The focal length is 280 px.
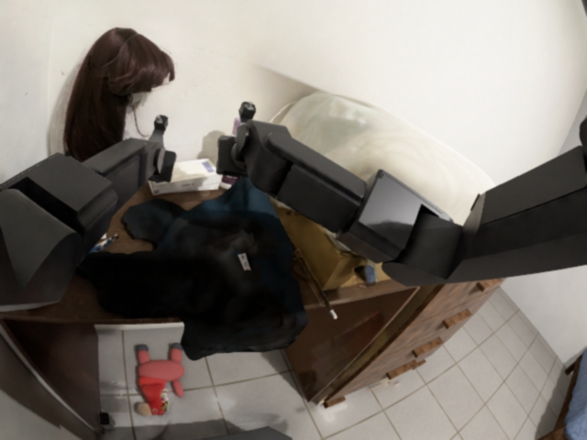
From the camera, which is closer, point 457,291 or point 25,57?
point 25,57

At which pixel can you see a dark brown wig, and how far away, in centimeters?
(98, 112), 44.8 centimeters

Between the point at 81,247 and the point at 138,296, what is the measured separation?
0.478 feet

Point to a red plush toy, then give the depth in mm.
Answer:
(154, 384), 874 mm

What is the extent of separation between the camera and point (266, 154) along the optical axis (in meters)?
0.355

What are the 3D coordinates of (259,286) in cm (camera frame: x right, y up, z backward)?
(-5.3, -10.3, -42.5)

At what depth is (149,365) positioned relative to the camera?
0.926m

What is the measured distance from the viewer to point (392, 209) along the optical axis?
35.7 centimetres

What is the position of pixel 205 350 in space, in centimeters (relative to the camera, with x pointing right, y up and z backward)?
(-12.0, -18.0, -34.6)

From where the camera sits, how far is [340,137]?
54.8 centimetres

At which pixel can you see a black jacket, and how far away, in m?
(239,263), 0.405 m

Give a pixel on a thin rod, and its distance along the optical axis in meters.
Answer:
[298,254], 0.579 meters

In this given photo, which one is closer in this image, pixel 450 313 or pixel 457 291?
pixel 457 291

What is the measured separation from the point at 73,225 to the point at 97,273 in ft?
0.547

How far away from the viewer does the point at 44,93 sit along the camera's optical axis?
425mm

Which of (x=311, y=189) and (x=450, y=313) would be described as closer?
(x=311, y=189)

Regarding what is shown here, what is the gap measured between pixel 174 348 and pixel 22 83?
43.29 inches

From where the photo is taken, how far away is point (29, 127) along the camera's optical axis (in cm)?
38.9

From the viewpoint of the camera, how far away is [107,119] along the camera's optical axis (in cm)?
46.7

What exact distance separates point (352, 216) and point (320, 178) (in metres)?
0.068

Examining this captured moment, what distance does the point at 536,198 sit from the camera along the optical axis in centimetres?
16.6
